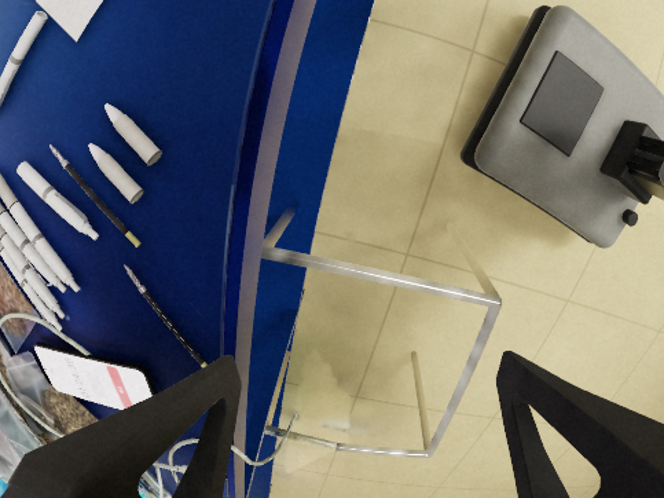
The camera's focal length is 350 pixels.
> Compute the x-y correction (end-effector frame, no approach) needed to point the gripper at the phone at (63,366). No need to be exact. Tell me briefly.
Translate 30cm left and 11cm down.
> Tell me how to nudge the arm so it's aiming right at the white paper sheet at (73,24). No need to be exact. Tell me briefly.
Jog 19cm left and 17cm up.
> Sideways, where's pixel (235,277) compared to the fingertips? No need to be exact. Tell me briefly.
My estimate is 9cm left.
